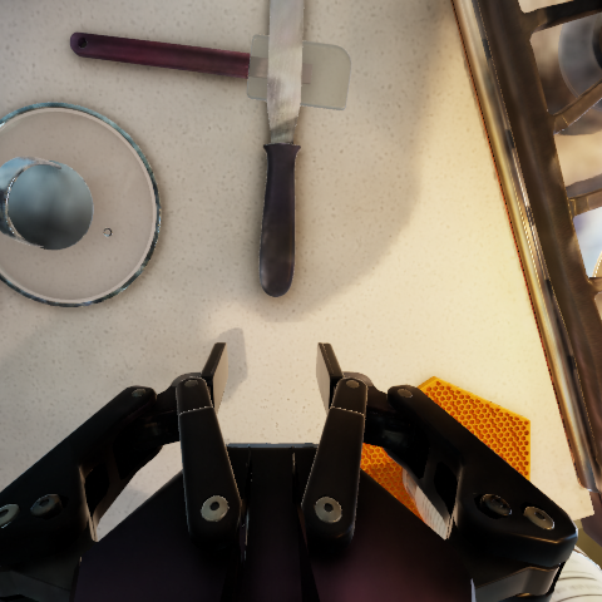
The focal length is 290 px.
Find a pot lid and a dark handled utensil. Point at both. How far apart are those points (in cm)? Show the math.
Pot lid: pixel (65, 183), depth ≈ 23.7 cm
Dark handled utensil: pixel (287, 64), depth ≈ 23.9 cm
Difference across the image ≈ 20.5 cm
Depth difference = 23.9 - 23.7 = 0.2 cm
Distance = sqrt(difference across the image^2 + depth difference^2) = sqrt(20.5^2 + 0.2^2) = 20.5 cm
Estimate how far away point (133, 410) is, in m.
0.10
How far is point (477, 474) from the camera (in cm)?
7.8
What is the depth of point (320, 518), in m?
0.06
